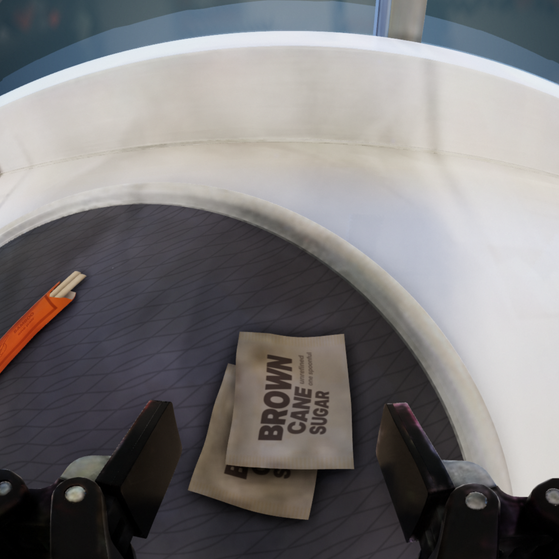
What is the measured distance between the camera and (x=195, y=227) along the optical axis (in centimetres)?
20.3

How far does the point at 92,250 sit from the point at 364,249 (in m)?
0.188

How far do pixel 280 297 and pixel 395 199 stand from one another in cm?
14.4

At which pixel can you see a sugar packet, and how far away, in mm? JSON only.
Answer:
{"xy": [313, 381], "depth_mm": 129}

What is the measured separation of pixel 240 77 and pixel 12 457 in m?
0.334

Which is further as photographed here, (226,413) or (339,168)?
(339,168)

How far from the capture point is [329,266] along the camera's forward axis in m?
0.176

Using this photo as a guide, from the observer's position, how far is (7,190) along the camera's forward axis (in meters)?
0.303

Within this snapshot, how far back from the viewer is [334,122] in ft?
0.940

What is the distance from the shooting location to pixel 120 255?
19.1 centimetres

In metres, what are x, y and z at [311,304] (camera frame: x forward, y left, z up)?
(0.164, -0.016, -0.013)

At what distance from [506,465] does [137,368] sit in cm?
17.7

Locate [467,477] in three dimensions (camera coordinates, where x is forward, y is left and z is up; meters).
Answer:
(0.055, -0.043, -0.046)

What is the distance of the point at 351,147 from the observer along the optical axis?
0.297m

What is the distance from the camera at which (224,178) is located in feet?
0.882

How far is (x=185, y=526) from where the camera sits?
0.100 meters

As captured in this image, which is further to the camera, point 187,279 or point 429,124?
point 429,124

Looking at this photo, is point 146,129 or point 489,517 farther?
point 146,129
